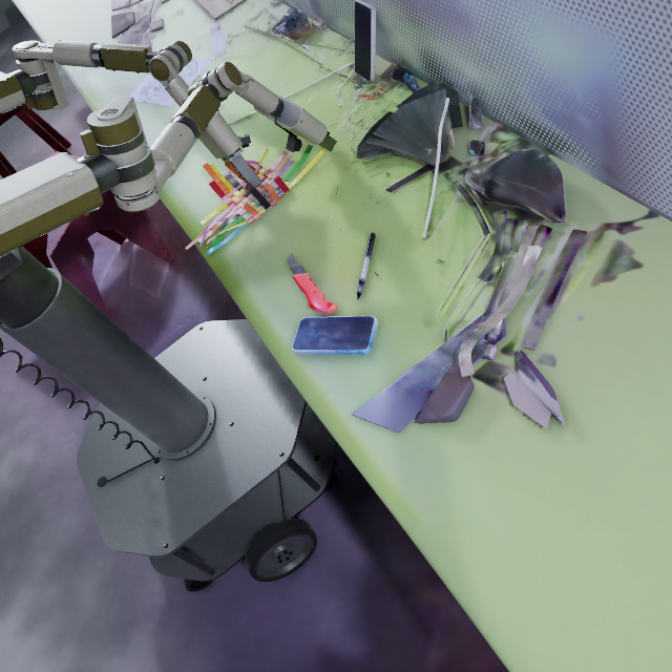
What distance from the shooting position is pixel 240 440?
1709mm

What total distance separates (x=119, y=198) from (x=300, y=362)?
1.365 ft

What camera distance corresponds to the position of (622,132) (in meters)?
1.052

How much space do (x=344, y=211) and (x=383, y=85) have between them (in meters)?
0.387

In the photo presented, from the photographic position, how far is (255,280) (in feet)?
4.569

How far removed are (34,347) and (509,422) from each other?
936 millimetres

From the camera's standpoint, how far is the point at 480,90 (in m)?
1.347

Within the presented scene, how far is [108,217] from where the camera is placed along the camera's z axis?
2.560 meters

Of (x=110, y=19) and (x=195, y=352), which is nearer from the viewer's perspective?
(x=195, y=352)

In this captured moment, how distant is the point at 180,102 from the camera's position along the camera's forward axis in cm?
145.2

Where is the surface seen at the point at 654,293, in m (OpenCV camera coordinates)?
(0.479, -0.064, 1.038)

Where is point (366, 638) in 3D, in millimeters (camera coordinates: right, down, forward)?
(76, 739, 1684)

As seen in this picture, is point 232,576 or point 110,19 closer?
point 232,576

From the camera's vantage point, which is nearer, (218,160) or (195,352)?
(218,160)

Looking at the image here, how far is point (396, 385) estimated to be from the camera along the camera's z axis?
1.117 meters

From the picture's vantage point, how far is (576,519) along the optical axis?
2.957ft

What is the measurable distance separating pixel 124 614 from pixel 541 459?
4.899ft
